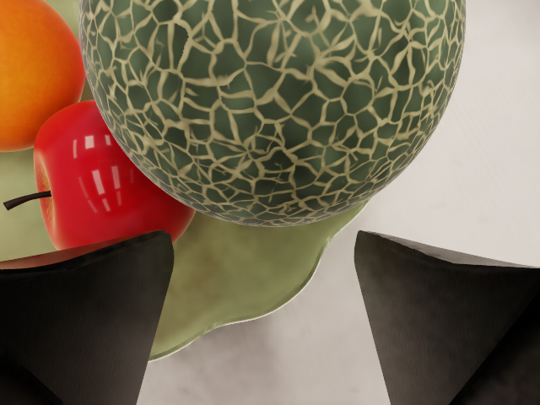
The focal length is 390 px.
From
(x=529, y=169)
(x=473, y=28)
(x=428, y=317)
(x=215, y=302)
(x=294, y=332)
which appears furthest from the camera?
(x=473, y=28)

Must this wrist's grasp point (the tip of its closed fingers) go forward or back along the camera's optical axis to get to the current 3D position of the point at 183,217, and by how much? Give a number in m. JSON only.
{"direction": "forward", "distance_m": 0.051}

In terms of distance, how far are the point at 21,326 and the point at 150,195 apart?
103 millimetres

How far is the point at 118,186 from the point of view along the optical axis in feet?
0.480

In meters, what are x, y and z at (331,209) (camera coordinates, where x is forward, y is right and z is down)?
(0.121, 0.019, 0.002)

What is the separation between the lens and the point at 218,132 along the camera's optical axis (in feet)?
0.307

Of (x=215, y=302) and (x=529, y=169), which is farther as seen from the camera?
(x=529, y=169)

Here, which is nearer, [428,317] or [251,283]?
[428,317]

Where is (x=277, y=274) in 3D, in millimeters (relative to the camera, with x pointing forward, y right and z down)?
(168, 3, 31)

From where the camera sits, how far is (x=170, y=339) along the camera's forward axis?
0.148 metres

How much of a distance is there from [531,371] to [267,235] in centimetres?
15.1

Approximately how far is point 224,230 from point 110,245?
4.92 inches

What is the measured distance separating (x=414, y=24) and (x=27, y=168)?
20.8 cm

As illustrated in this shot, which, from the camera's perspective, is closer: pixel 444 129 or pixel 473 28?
pixel 444 129

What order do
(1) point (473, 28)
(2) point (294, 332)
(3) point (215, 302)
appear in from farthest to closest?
1. (1) point (473, 28)
2. (2) point (294, 332)
3. (3) point (215, 302)

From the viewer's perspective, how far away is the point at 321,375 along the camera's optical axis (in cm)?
19.8

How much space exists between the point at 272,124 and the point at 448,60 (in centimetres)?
5.3

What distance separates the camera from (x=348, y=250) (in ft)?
0.719

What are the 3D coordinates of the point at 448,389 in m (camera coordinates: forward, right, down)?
(0.068, 0.032, 0.033)

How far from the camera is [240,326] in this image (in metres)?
0.205

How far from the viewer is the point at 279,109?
0.089 meters

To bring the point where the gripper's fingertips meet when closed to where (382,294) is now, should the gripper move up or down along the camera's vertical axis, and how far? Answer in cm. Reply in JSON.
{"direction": "down", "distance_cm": 1.8}

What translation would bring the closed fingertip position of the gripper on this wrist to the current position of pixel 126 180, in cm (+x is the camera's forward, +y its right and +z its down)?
(2.6, -5.3, -1.5)

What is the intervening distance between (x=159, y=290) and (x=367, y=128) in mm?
76

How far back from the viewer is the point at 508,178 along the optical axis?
0.771 ft

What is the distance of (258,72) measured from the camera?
8.5 centimetres

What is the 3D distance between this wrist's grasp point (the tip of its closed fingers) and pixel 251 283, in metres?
0.059
